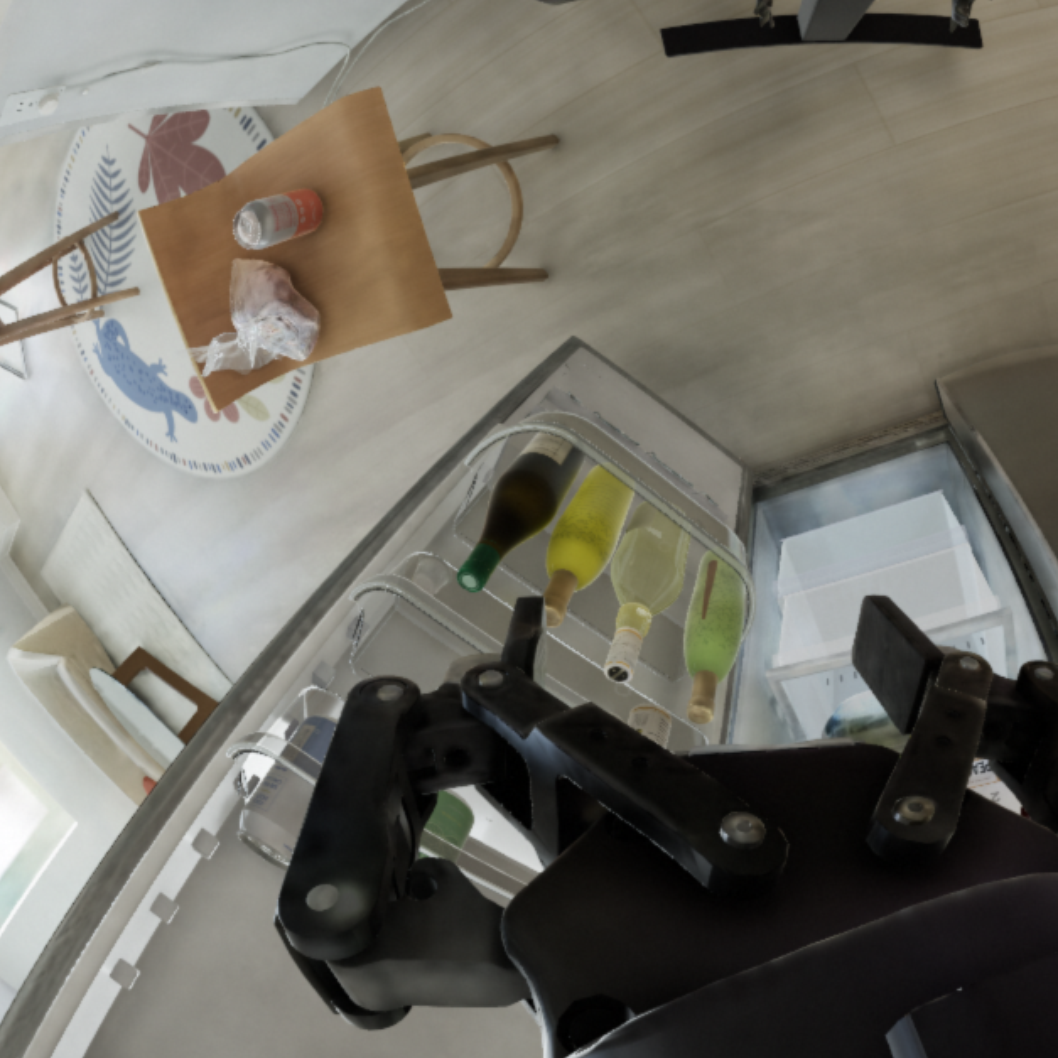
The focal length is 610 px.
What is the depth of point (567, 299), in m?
1.28
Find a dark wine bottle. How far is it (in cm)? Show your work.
Pixel: (532, 481)
Opposite edges: (489, 497), (539, 531)
Size in the image = sqrt((539 - 489)**2 + (531 - 497)**2) = 60 px
Actual size ~ 6.3 cm
Depth = focal length * actual size / size in the image = 610 * 6.3 / 60 = 64.0 cm
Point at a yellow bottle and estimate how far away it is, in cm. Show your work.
Pixel: (589, 510)
Opposite edges: (552, 532), (605, 567)
Size in the image = sqrt((605 - 552)**2 + (567 - 532)**2) = 64 px
Actual size ~ 6.7 cm
Depth = focal length * actual size / size in the image = 610 * 6.7 / 64 = 63.9 cm
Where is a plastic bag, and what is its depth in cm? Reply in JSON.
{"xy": [280, 329], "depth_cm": 62.5}
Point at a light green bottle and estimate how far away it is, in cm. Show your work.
Pixel: (728, 589)
Opposite edges: (685, 634), (740, 643)
Size in the image = sqrt((740 - 685)**2 + (643 - 634)**2) = 56 px
Actual size ~ 6.3 cm
Depth = focal length * actual size / size in the image = 610 * 6.3 / 56 = 68.6 cm
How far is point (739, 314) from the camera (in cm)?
120.2
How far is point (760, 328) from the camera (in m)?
1.21
